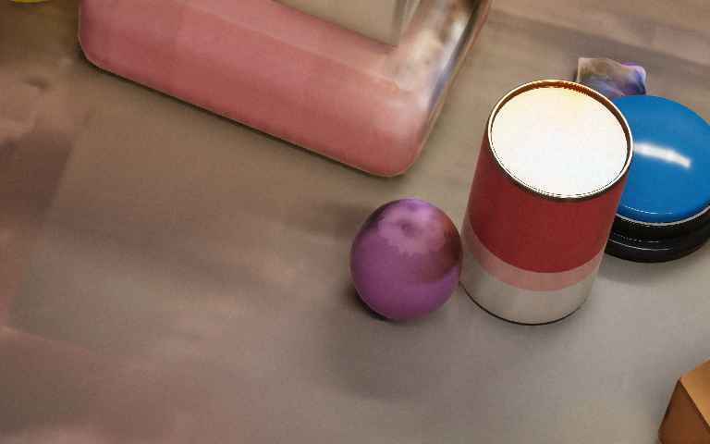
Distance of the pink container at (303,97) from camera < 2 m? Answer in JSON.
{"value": true}
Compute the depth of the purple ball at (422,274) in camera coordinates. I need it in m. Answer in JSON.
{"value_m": 1.27}
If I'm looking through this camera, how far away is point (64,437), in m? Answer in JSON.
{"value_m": 1.26}
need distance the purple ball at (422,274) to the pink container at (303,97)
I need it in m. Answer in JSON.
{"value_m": 0.11}
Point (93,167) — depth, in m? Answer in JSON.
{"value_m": 1.35}
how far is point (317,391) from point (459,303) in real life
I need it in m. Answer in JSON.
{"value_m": 0.08}
